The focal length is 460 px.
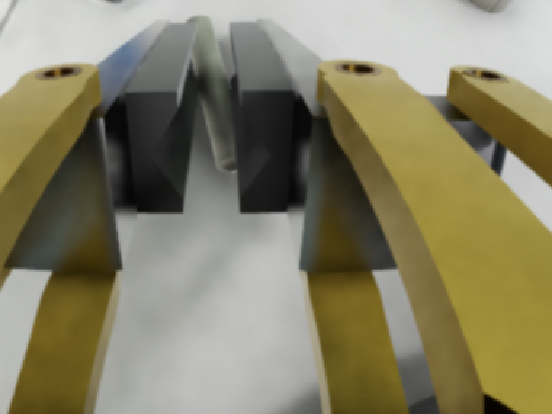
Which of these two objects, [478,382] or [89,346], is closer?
[478,382]

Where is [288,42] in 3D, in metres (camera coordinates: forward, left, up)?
(0.090, -0.003, 0.033)

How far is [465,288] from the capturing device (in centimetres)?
2.0

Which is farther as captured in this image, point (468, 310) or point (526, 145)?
point (526, 145)

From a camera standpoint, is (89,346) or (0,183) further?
(89,346)

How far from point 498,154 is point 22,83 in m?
0.060

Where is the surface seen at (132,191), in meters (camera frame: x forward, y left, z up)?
(0.068, 0.022, 0.002)

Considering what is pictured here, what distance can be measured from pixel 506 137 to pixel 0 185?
0.046 meters

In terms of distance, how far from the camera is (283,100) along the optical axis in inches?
2.52

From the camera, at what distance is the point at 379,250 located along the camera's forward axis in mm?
62

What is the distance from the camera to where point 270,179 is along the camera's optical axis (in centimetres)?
7.0

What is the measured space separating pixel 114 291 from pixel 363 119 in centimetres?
4.0

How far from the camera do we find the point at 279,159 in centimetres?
6.9

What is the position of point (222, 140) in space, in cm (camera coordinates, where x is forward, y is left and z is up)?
(11.7, 1.4, 1.7)

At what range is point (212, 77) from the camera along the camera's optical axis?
0.400 feet

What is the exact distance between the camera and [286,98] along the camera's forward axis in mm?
64

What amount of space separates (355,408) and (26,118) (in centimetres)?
4.2

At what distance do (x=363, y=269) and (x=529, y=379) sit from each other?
0.048 meters

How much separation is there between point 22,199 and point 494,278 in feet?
0.096

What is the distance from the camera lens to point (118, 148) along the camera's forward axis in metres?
0.058

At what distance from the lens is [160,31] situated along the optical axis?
0.331 feet
